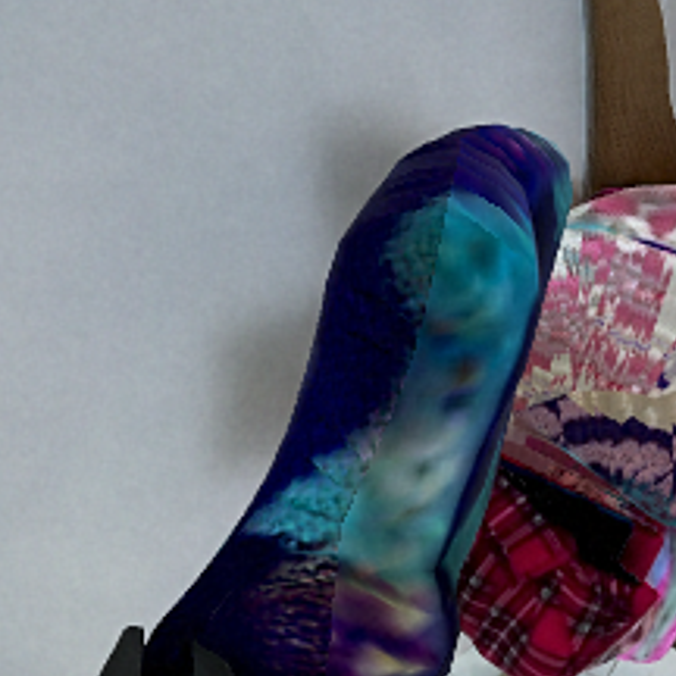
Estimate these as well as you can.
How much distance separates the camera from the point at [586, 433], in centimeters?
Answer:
33.7 centimeters.
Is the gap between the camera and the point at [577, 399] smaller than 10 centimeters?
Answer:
No.
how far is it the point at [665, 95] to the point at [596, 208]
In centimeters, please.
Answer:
15.2 centimeters.
